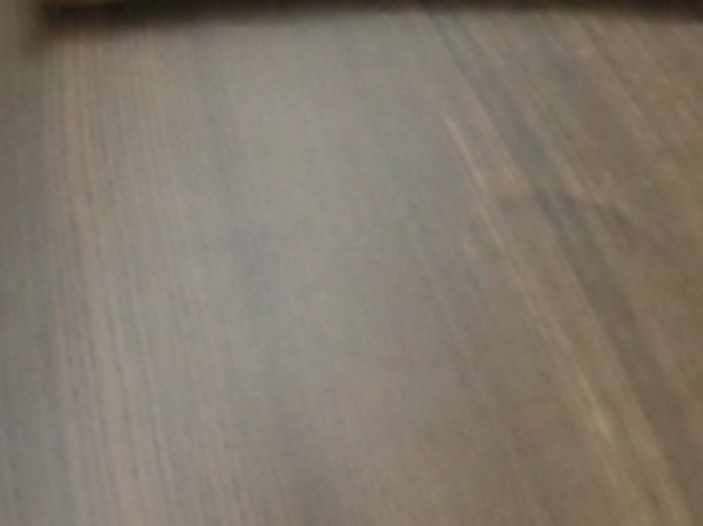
> Which is farther out, the point at (55, 53) or the point at (540, 430)?
[A] the point at (540, 430)
[B] the point at (55, 53)
B
> Depth estimate for the point at (321, 462), please.
[A] 9.9cm
[B] 5.1cm
[C] 19.5cm
[D] 38.1cm
C
> the depth at the point at (582, 169)?
[A] 18.7cm
[B] 27.2cm
B
> I'd like the distance from the camera to the point at (684, 276).
[A] 102.8cm
[B] 12.5cm
[C] 25.2cm
[D] 50.9cm
C
> Quick one: the point at (120, 502) nearer the lens than the point at (445, 164)?
[A] Yes
[B] No
A
> Quick check: how far is the point at (120, 502) from the point at (684, 276)?
[A] 18.4cm
[B] 6.5cm
[C] 10.9cm
A
